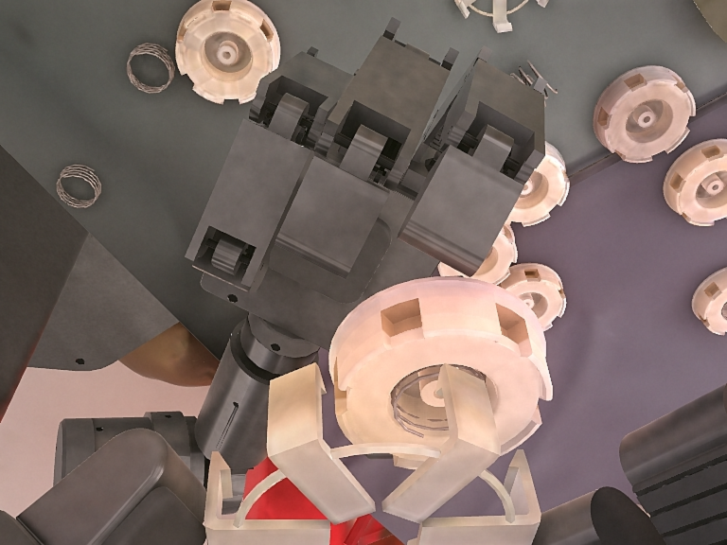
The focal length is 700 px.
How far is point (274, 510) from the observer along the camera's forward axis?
1108mm

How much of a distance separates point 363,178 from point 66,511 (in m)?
0.112

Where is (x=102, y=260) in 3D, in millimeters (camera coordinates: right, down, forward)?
(-321, -15, 861)

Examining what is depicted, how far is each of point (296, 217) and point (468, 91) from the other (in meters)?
0.061

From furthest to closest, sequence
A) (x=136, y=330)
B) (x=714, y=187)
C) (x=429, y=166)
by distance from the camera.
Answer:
(x=136, y=330) → (x=714, y=187) → (x=429, y=166)

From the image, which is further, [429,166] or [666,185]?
[666,185]

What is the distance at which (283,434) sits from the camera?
111 mm

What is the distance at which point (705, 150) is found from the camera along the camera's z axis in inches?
19.65

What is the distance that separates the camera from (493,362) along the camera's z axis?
187 mm

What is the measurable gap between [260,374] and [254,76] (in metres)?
0.190

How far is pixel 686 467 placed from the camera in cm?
10.8

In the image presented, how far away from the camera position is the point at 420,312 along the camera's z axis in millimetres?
182

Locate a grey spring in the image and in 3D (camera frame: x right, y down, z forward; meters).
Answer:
(133, 52), at (-0.143, -0.137, 0.434)

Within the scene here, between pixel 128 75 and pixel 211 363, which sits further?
pixel 211 363

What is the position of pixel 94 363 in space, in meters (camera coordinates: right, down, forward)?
(-0.371, 0.126, 0.963)

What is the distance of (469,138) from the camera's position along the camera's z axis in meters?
0.191

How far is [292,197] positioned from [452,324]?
89mm

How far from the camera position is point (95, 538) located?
109 millimetres
